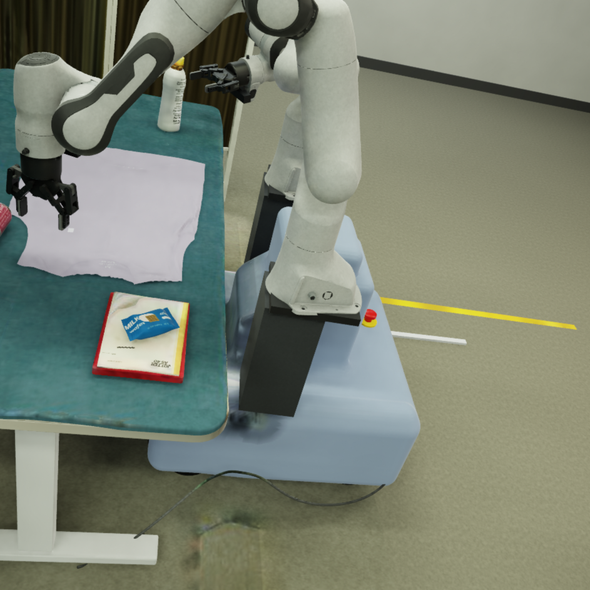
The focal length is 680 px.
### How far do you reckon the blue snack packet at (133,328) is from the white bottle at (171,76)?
0.97 m.

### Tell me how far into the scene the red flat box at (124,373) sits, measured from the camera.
1.24 m.

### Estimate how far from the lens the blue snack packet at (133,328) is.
1.29 m.

